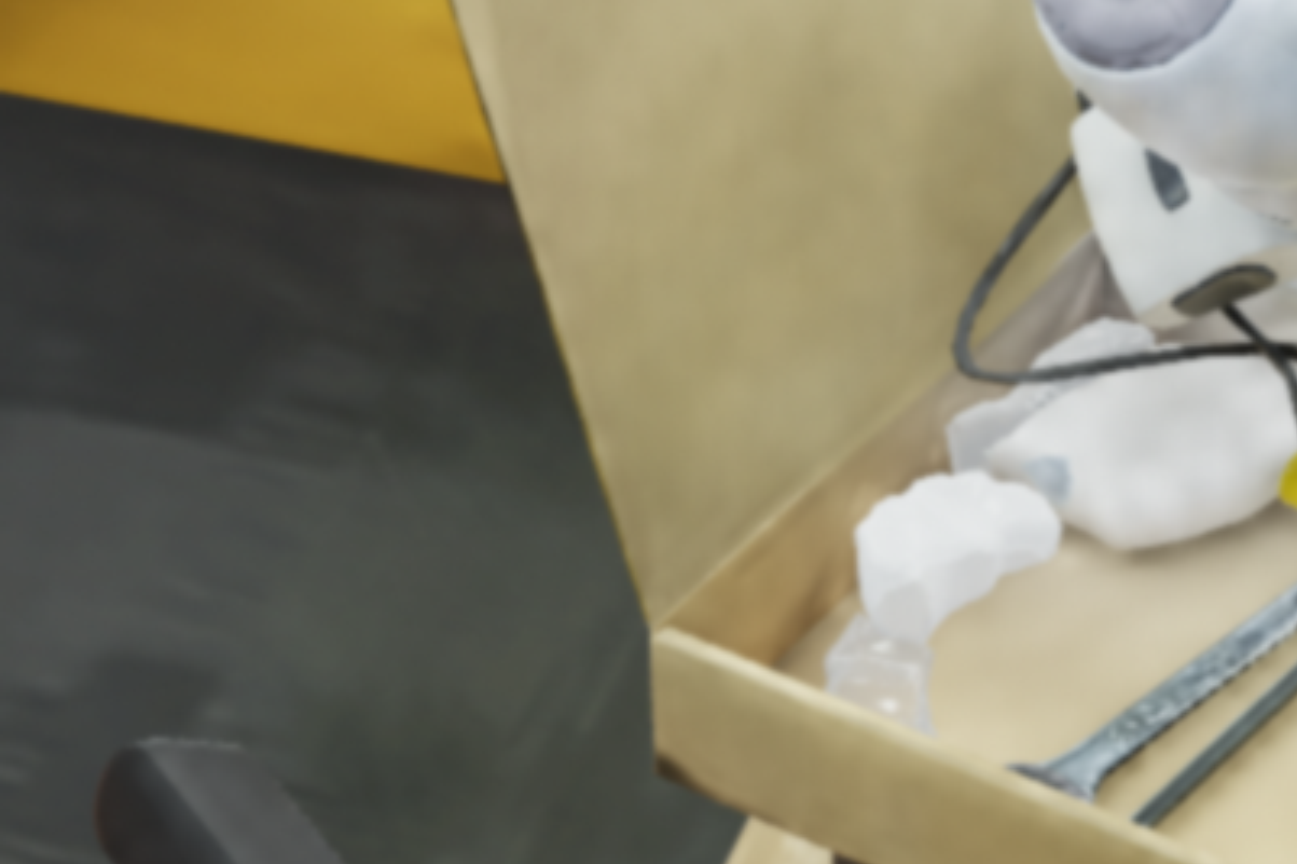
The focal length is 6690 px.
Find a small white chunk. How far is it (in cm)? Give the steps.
Position in the image: (910, 532)
Edges: (911, 488), (982, 595)
Size in the image = sqrt((982 - 911)^2 + (595 - 488)^2) = 128 px
True size: about 3.8 cm
Depth = focal length * true size / size in the image = 6690 * 3.8 / 128 = 198.6 cm
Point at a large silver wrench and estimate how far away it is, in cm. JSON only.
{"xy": [1117, 736], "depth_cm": 189.8}
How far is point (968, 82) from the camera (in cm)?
196.3
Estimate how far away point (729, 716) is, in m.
1.864
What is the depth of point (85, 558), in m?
3.413
